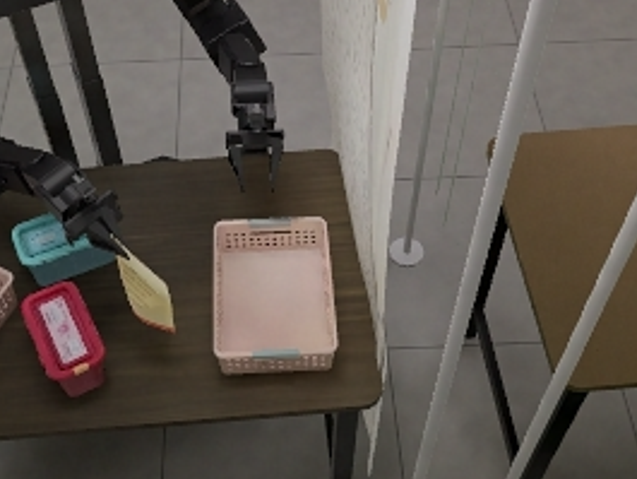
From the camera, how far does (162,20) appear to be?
327.9 cm

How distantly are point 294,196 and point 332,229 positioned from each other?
0.115 meters

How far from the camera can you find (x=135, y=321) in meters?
1.649

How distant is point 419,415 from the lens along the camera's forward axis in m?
2.355

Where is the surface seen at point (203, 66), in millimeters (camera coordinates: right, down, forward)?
(-409, -611, 3134)

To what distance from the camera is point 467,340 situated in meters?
2.490

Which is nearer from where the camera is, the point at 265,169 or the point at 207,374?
the point at 207,374

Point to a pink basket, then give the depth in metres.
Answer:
(289, 282), 1.701 metres

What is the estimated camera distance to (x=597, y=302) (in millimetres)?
1198

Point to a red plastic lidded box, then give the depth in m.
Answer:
(75, 350), 1.501 m

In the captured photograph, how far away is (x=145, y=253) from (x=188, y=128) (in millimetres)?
1279

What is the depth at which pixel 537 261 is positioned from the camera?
174.3 centimetres

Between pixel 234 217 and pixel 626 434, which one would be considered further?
pixel 626 434

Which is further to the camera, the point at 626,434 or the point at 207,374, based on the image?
the point at 626,434

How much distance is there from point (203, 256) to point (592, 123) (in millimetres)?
1721

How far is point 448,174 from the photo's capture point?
2.846m

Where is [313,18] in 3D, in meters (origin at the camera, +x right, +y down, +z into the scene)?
(-0.021, -0.814, 3.291)

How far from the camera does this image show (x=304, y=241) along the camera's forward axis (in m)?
1.763

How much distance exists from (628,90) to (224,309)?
1.967 meters
